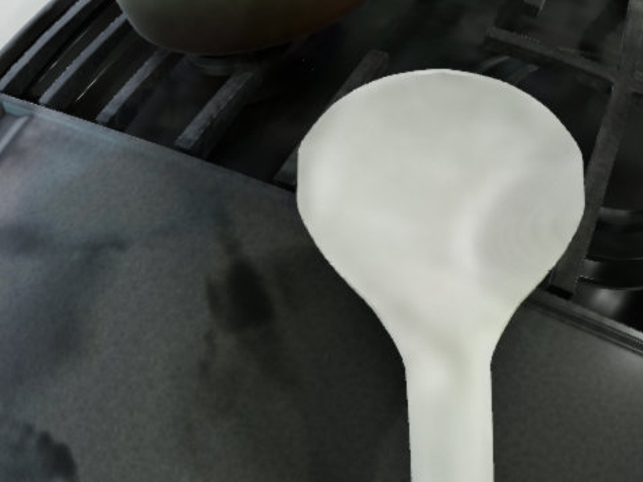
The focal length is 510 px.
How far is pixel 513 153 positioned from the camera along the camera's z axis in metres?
0.145

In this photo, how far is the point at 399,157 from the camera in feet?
0.504

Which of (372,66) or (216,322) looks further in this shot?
(372,66)

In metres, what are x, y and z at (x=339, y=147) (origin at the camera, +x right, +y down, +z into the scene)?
(0.005, -0.028, 0.150)

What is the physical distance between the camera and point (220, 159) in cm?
28.8

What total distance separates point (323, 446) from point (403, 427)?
0.028 m

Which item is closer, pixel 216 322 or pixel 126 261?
pixel 216 322

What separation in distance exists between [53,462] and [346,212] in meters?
0.150

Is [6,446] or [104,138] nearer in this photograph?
[6,446]

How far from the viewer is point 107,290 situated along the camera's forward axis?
203mm

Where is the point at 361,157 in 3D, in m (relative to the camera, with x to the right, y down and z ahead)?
(0.012, -0.025, 0.152)

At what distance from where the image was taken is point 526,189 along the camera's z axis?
0.474 ft

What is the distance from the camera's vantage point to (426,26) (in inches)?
12.78

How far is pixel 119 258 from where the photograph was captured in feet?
0.687

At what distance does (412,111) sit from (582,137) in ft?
0.521

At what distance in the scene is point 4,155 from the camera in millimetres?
260

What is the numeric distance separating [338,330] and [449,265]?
52 millimetres
